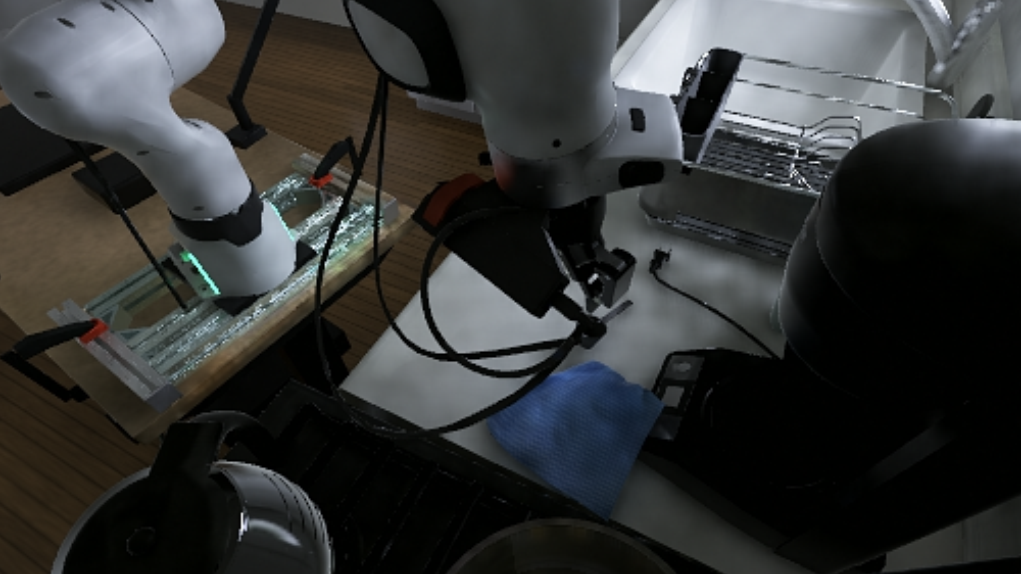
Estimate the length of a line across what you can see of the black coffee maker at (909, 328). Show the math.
Actual size: about 21.3 cm
Endpoints: (835, 169), (994, 508)
Size in the image = sqrt((994 - 835)^2 + (508 - 169)^2) = 374 px
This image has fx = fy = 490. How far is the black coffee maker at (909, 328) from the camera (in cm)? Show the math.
Distance from the camera = focal length * actual size / size in the image = 490 * 21.3 / 374 = 27.9 cm
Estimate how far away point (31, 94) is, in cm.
46.1
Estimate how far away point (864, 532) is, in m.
0.362
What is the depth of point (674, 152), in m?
0.321
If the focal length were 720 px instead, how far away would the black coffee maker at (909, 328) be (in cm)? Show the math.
Distance from the camera = focal length * actual size / size in the image = 720 * 21.3 / 374 = 41.0 cm
